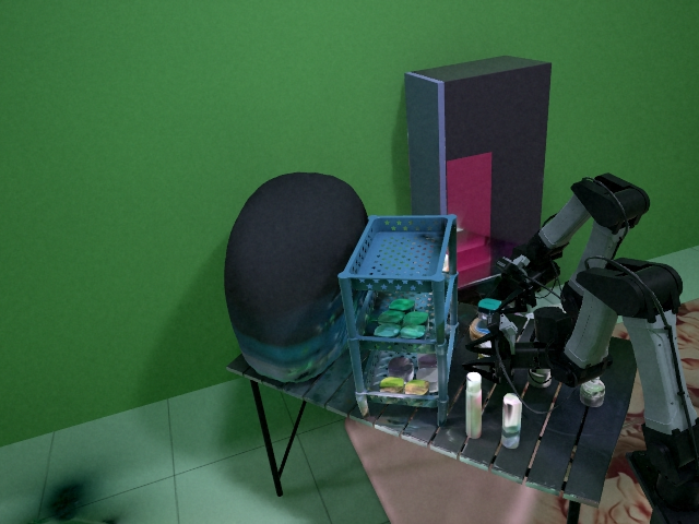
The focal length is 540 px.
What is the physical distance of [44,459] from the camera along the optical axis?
187.5 cm

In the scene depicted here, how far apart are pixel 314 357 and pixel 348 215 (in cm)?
38.0

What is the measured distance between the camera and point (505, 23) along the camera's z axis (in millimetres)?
1929

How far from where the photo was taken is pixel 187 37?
1.603 meters

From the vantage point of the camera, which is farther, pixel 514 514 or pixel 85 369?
pixel 85 369

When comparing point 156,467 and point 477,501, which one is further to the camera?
point 156,467

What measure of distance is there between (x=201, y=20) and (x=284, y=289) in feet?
3.003

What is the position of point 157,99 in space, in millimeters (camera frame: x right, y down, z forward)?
(-594, -502, 1645)

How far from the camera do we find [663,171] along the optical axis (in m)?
2.475

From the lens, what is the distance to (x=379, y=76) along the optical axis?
73.02 inches

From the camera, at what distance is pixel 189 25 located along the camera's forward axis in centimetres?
159.2

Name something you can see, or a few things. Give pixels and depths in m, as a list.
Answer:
- cylindrical container [512, 437]: 1.074 m
- slim cosmetic bottle [471, 407]: 1.082 m
- blue plastic rack [434, 344]: 1.054 m

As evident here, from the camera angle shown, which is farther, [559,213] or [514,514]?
[514,514]

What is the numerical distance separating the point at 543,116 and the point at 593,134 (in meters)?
0.582

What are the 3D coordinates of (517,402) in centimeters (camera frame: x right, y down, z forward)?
(31.7, 26.6, 104.0)

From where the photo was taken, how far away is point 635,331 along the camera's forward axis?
34.96 inches

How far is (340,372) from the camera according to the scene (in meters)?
1.347

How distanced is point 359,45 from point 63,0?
2.913ft
